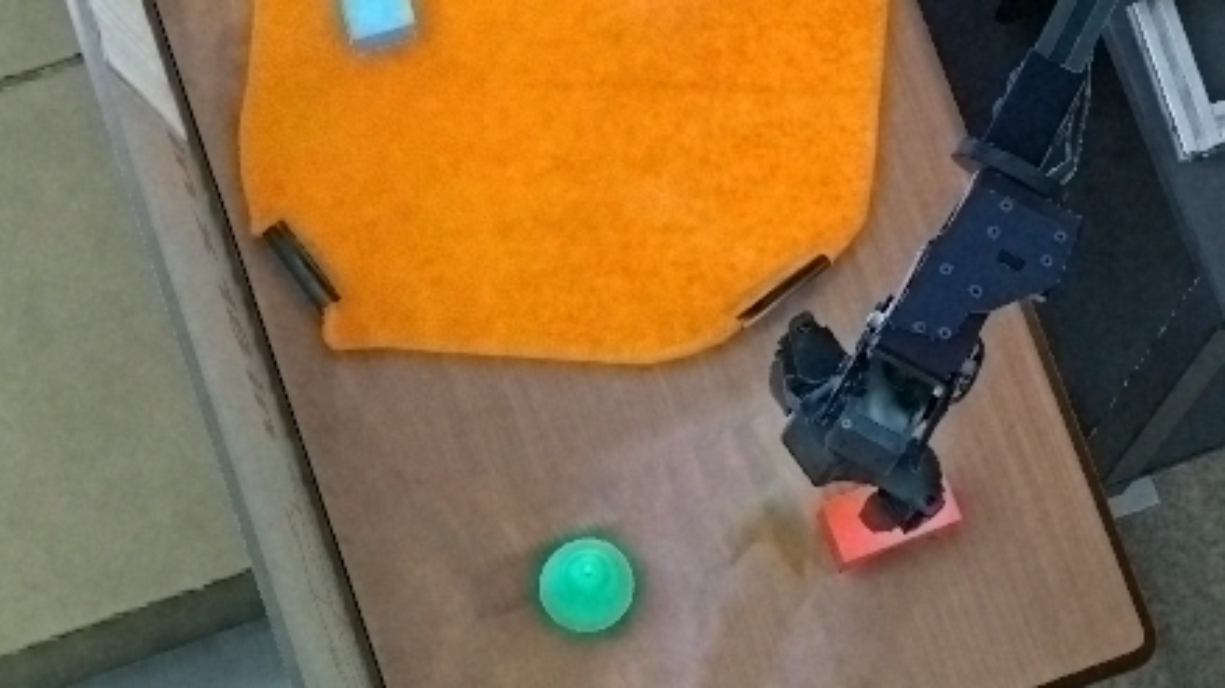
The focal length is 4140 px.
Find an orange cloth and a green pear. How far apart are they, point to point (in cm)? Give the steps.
Orange cloth: at (493, 152), depth: about 193.5 cm
Green pear: at (591, 594), depth: about 183.4 cm
Offset across the image: about 19.9 cm
Depth offset = 193.5 - 183.4 = 10.1 cm
Distance = sqrt(offset across the image^2 + depth offset^2) = sqrt(19.9^2 + 10.1^2) = 22.3 cm
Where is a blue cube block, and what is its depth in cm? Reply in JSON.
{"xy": [381, 4], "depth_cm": 192.3}
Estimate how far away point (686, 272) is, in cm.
192.8
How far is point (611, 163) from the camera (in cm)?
194.0
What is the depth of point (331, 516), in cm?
187.6
